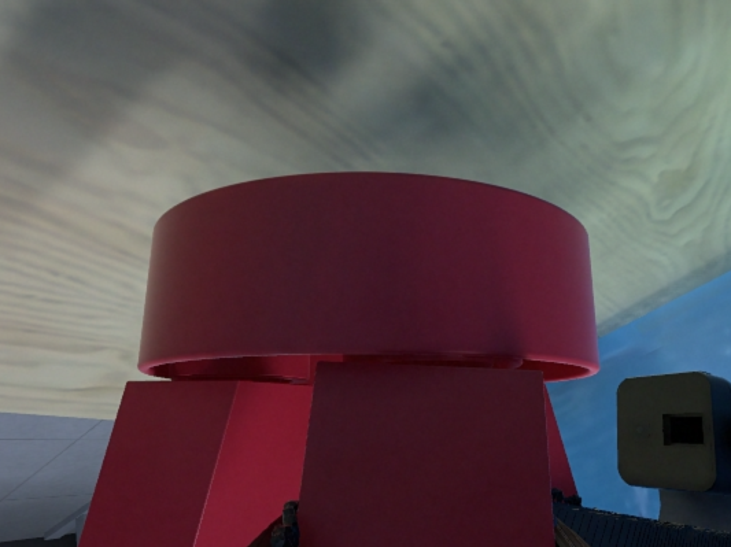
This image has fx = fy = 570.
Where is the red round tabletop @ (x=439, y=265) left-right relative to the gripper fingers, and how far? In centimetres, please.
0.3 cm to the right, approximately.

